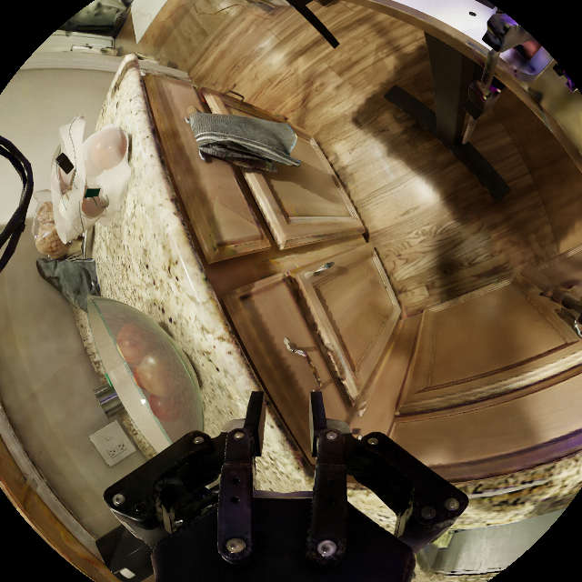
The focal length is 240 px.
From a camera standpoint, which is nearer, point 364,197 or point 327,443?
point 327,443

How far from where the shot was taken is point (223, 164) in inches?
15.51

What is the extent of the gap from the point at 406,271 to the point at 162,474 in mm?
1059

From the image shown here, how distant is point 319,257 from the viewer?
0.588 meters

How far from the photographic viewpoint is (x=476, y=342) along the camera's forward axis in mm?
448

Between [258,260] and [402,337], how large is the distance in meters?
0.585

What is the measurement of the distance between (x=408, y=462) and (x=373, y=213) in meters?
1.031

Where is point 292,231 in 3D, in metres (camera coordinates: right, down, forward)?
(0.003, -0.121, 0.483)

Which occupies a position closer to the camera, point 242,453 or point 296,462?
point 242,453

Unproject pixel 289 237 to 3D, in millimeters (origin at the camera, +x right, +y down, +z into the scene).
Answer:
(-3, -104, 467)

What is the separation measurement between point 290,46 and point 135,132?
1302mm

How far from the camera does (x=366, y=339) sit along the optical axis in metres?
0.599

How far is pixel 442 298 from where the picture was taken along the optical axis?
89.6cm

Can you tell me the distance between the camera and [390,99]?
680 millimetres

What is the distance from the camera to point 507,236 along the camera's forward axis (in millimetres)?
668

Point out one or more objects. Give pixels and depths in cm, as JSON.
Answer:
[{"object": "bowl", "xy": [129, 356], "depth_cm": 18.3}, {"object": "striped towel", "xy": [250, 143], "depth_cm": 38.7}, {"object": "brown cabinet door", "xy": [337, 306], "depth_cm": 54.9}, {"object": "wooden drawer", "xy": [279, 313], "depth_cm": 37.3}, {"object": "translucent produce bag", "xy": [85, 206], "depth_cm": 25.8}]

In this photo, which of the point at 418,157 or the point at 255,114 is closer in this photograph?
the point at 255,114

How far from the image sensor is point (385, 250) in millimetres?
988
